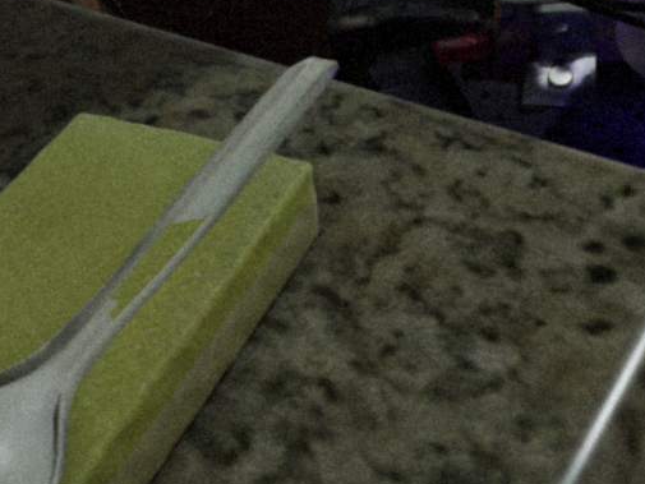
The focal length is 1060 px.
The depth of the spot at [304, 455] is 209 mm.
In camera coordinates, the spot at [116, 304] has a depth of 212 mm.
Measured point to point, the spot at [288, 376] and the white plastic spoon at [13, 423] are 64 mm apart.
The nearer to the camera, of the white plastic spoon at [13, 423] and the spot at [59, 227], is the white plastic spoon at [13, 423].
Measured from the camera, the closer of the spot at [469, 90] and the spot at [445, 325] is the spot at [445, 325].
From where the picture was taken, the spot at [548, 446] is about 207 mm away.
The depth of the spot at [288, 376] is 225 mm.
